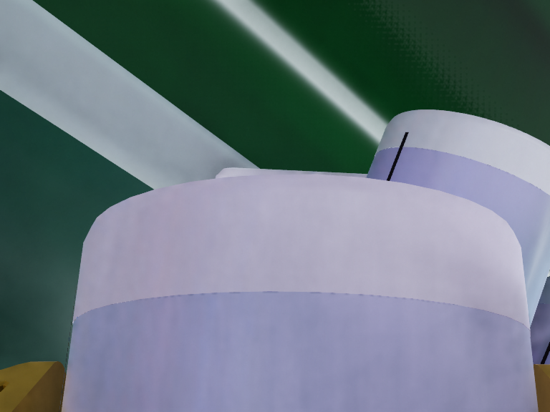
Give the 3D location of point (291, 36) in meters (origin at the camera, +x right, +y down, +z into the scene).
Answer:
(0.009, -0.094, 0.358)

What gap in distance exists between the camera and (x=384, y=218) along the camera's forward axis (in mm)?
69

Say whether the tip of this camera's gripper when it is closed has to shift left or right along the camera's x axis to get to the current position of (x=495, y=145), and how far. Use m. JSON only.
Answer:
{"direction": "right", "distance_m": 0.060}

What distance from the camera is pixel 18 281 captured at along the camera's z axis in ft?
0.91

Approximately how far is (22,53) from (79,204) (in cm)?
6.9

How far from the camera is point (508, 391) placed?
7.1 cm

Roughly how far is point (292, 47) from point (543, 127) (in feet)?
0.74

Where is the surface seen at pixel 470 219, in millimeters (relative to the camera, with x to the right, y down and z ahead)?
(23, 2, 75)

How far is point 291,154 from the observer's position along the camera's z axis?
0.36 m

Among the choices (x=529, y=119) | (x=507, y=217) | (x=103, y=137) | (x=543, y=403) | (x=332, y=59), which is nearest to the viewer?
(x=543, y=403)

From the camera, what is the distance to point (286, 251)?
67 mm

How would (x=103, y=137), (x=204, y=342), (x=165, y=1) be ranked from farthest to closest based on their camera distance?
(x=165, y=1) > (x=103, y=137) > (x=204, y=342)

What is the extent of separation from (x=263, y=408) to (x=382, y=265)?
0.062ft

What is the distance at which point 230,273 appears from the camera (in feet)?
0.22

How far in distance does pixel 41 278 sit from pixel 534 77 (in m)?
0.37

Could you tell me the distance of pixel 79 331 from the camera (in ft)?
0.26

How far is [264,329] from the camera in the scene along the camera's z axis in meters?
0.06

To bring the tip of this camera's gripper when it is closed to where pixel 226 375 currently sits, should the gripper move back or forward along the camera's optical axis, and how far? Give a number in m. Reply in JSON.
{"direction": "back", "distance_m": 0.032}

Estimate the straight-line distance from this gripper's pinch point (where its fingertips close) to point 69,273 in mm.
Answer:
215

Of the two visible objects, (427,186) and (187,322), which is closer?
(187,322)

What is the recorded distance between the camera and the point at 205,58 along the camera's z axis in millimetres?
331

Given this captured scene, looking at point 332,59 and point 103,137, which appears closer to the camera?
point 103,137

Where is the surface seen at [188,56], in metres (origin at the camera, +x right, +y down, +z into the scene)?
(-0.043, -0.075, 0.326)

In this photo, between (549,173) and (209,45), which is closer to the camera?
(549,173)

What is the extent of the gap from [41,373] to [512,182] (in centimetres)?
14.0

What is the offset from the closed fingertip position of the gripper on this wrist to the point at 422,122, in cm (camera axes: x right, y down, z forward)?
(4.2, -5.1, 10.0)
